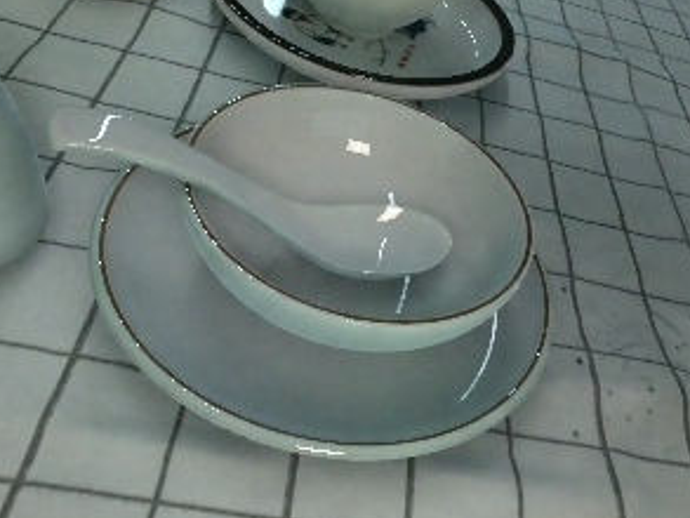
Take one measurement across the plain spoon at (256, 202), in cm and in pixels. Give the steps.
Real size ≈ 13.8 cm
Opposite edges: (47, 135), (439, 261)
Size in the image = √((439 - 47)² + (261 - 135)²) = 412 px
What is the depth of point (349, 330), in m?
0.18
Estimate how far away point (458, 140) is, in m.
0.26
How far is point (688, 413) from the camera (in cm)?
25.8
